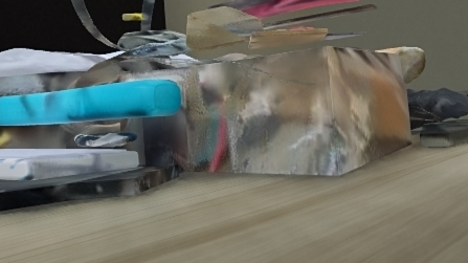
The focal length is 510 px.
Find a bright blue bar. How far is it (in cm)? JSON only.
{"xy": [154, 95], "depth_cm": 22.2}
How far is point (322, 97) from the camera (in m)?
0.222
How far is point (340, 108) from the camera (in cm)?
22.7
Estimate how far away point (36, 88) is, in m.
0.318
